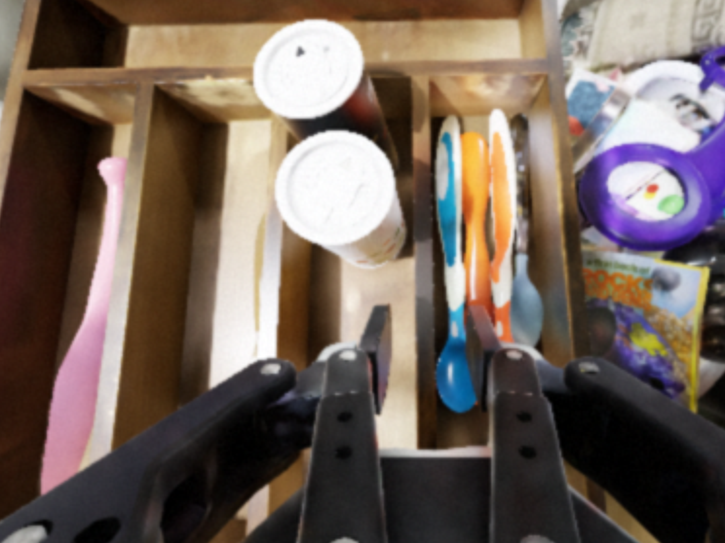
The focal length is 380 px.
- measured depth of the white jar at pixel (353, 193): 13.2 centimetres
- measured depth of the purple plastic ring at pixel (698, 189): 46.0 centimetres
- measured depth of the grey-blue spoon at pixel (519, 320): 19.1 centimetres
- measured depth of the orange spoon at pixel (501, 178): 19.7 centimetres
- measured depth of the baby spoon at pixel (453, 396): 19.3 centimetres
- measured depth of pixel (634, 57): 62.5 centimetres
